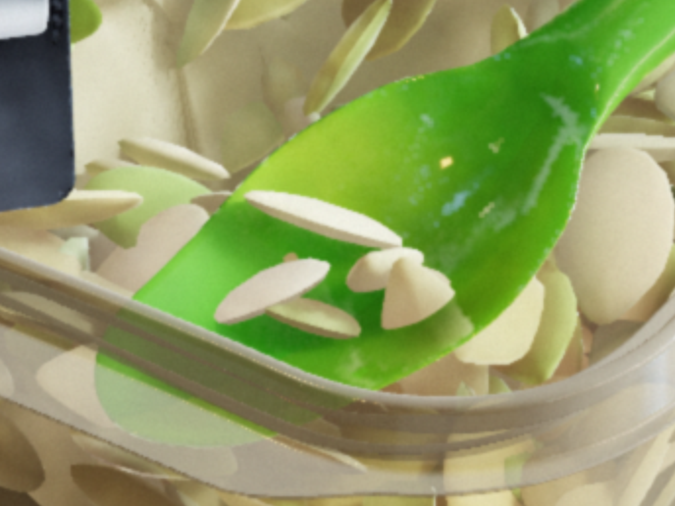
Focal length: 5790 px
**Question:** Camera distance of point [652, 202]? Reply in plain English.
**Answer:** About 567 millimeters.

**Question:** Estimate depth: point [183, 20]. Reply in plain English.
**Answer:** Looks like 594 millimeters.

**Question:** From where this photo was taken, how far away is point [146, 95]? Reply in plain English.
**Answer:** Depth: 592 millimeters.

